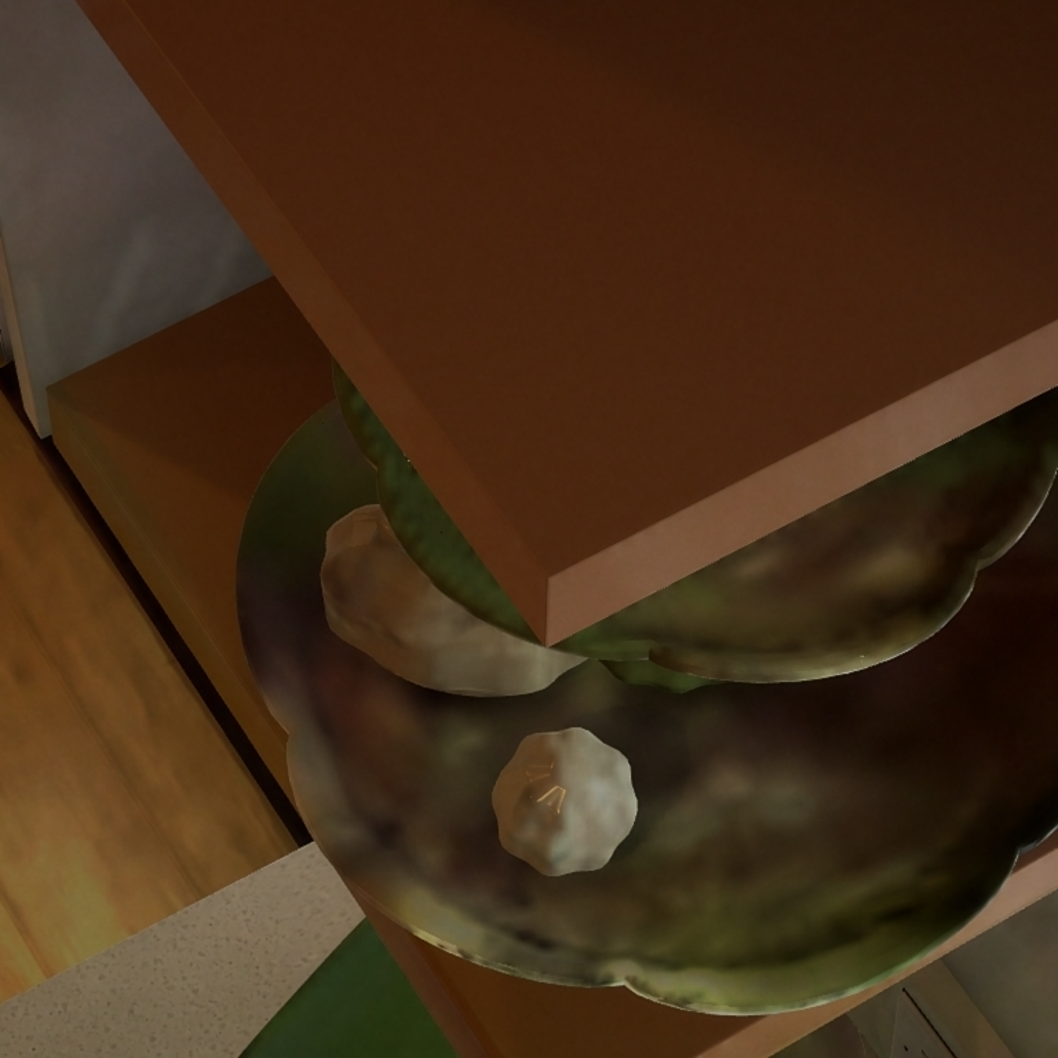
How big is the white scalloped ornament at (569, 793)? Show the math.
Physical size ≈ 4.6 cm
Endpoints: (526, 861), (603, 743)
Size in pixels = √((603 - 526)² + (861 - 743)²) = 141 px
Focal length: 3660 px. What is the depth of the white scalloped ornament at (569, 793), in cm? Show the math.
Depth = focal length × physical size / size in pixels = 3660 × 4.6 / 141 = 119.4 cm
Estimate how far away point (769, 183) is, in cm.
105.7
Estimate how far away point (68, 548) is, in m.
3.161
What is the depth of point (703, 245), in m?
1.044
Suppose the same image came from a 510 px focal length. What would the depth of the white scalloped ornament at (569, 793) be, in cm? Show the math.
Depth = focal length × physical size / size in pixels = 510 × 4.6 / 141 = 16.6 cm
